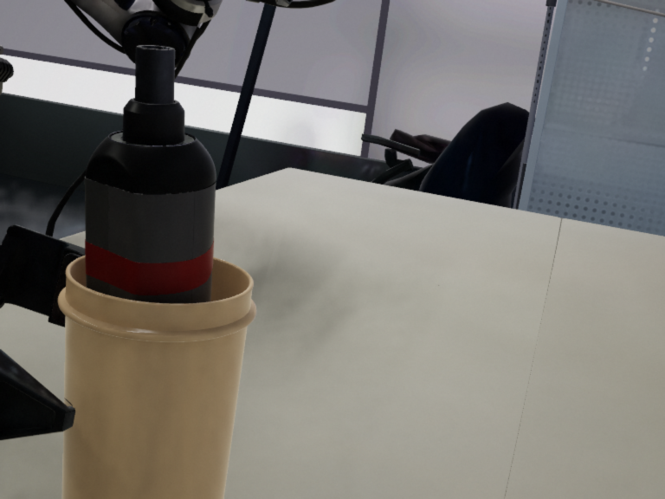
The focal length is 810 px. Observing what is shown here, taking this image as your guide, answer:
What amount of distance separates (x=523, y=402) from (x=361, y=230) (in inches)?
15.93

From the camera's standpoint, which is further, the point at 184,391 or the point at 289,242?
the point at 289,242

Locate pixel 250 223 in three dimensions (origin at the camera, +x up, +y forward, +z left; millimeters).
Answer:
(26, 830, 83)

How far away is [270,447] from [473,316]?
27.8 cm

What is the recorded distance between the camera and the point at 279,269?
685mm

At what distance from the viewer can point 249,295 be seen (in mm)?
244

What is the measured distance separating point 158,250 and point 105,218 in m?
0.018

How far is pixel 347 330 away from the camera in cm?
56.4

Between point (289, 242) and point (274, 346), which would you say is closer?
point (274, 346)

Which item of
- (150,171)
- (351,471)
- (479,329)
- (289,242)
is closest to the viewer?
(150,171)

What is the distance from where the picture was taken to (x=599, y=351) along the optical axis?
0.590 meters

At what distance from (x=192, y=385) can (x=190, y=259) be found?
0.036 m

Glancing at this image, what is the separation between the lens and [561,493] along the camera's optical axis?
387 mm

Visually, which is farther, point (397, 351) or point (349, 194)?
point (349, 194)

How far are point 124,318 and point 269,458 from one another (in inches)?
7.18

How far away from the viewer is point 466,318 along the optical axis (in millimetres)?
624

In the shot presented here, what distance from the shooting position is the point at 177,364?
0.743 feet

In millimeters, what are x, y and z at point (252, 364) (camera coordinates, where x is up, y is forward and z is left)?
(-69, 487, 48)

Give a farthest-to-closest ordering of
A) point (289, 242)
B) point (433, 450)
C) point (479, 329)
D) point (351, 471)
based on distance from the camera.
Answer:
1. point (289, 242)
2. point (479, 329)
3. point (433, 450)
4. point (351, 471)

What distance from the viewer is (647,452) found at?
44.1 centimetres

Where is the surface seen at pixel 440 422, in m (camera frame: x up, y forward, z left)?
(-0.094, 0.444, -0.059)

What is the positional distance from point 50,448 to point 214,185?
19.6 cm

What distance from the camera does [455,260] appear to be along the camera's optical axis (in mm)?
794
